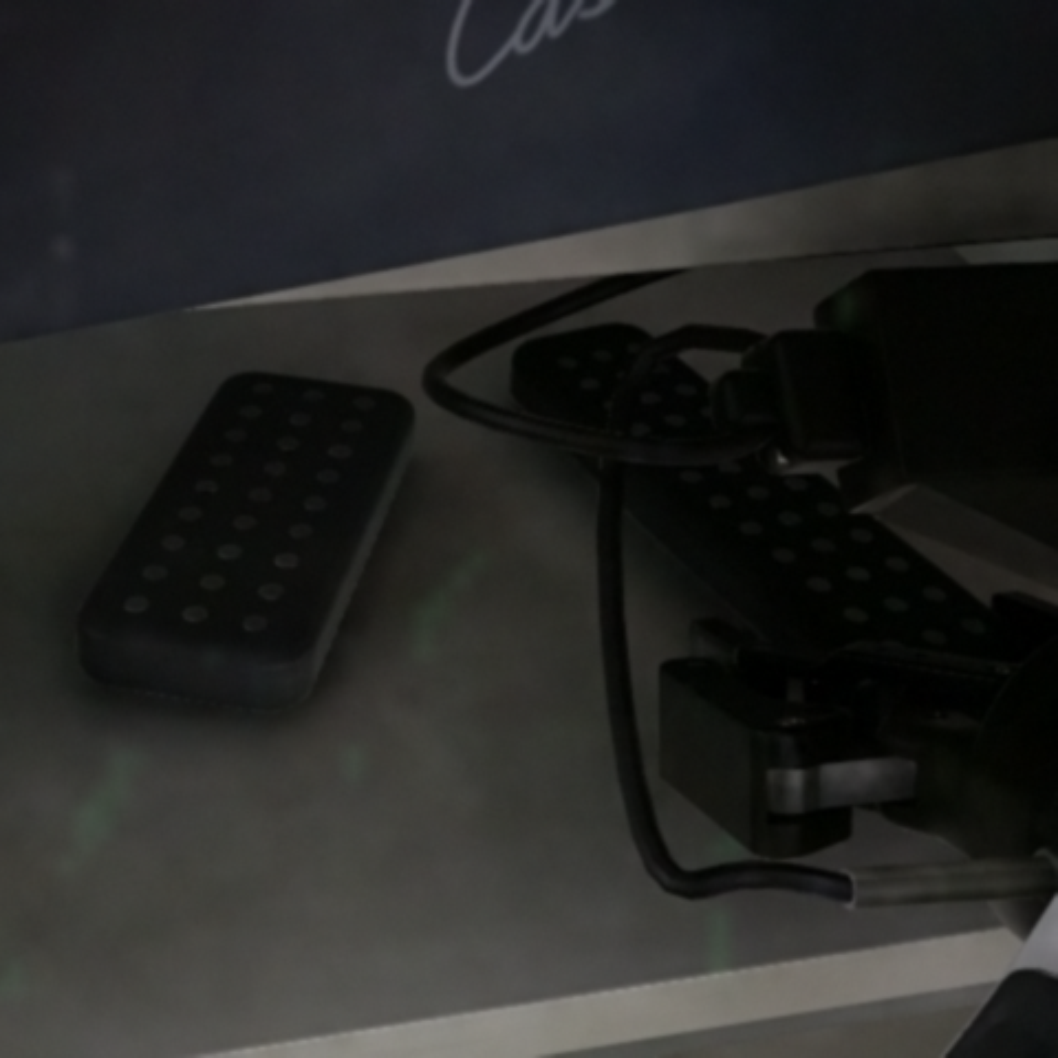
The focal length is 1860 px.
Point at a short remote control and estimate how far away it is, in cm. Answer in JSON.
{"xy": [234, 631], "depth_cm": 46.2}
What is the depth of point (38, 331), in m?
0.20
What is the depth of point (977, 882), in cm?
31.0
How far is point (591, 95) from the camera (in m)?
0.21
